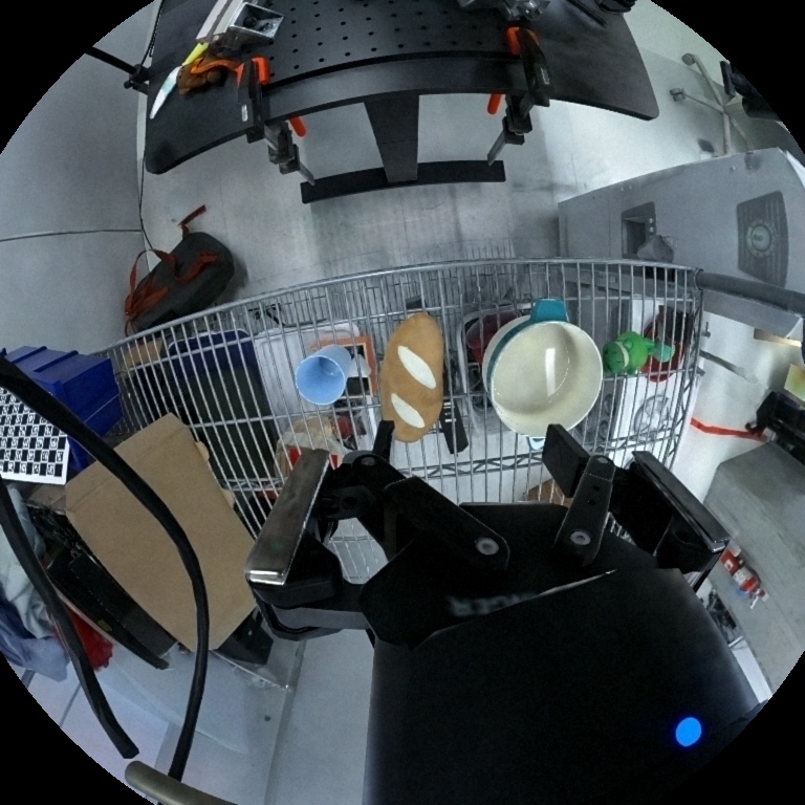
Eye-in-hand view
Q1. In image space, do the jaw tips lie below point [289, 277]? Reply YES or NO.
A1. YES

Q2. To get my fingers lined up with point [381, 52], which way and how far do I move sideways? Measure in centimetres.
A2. 5.9 cm to the left

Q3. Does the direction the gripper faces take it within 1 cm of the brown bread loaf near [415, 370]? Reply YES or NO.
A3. NO

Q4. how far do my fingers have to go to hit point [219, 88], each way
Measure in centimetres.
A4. 23.6 cm to the left, then 32.1 cm up, then 14.0 cm forward

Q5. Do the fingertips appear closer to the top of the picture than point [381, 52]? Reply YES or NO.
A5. NO

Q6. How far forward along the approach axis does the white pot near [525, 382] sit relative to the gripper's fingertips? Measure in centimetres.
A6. 19.2 cm

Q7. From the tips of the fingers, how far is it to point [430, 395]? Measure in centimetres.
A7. 14.8 cm

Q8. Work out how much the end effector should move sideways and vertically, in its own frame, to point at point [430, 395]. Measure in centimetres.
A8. 1.2 cm to the left, then 3.3 cm down

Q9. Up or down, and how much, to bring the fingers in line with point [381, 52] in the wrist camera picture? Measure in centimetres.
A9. 31.6 cm up

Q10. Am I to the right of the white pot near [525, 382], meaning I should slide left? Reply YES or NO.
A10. NO

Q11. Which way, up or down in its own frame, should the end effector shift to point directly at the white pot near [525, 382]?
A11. down

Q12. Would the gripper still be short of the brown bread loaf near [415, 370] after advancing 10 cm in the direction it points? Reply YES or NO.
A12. YES

